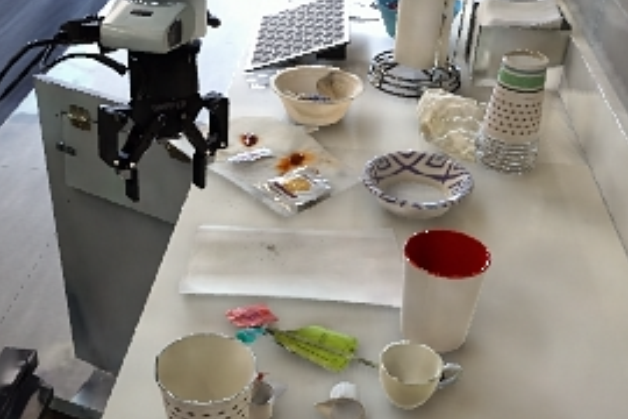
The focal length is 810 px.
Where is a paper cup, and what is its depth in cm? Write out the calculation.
Location: (201, 394)
Endpoints: (165, 407), (248, 407)
Apparent span = 248 - 165 = 83 px
True span ~ 6.9 cm
Distance = focal length * true span / apparent span = 810 * 6.9 / 83 = 67.3 cm
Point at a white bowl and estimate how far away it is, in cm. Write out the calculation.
Location: (310, 75)
Endpoints: (279, 95), (358, 95)
Apparent span = 358 - 279 = 79 px
True span ~ 12.5 cm
Distance = focal length * true span / apparent span = 810 * 12.5 / 79 = 128.2 cm
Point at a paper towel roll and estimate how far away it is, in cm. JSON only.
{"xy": [415, 10], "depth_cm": 135.7}
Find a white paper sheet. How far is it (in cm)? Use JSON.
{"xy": [298, 261], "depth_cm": 100.3}
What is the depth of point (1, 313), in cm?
227.5
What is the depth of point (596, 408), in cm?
81.2
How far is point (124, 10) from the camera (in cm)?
75.3
